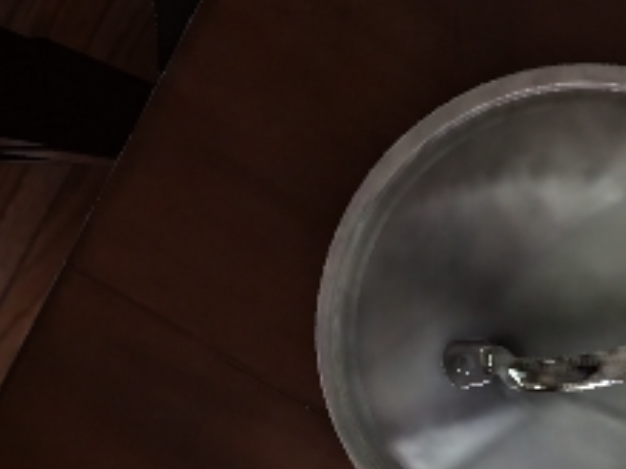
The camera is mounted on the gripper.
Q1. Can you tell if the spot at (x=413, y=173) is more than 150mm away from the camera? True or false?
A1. True.

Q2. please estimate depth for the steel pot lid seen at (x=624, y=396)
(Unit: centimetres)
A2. It's roughly 23cm from the lens.

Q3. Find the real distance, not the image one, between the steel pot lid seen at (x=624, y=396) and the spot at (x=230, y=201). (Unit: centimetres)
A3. Somewhere around 17cm.

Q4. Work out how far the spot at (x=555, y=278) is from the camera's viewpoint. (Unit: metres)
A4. About 0.23m from the camera.

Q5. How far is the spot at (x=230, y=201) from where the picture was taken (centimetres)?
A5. Looks like 30cm.

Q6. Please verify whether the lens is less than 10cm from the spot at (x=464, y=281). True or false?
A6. False.

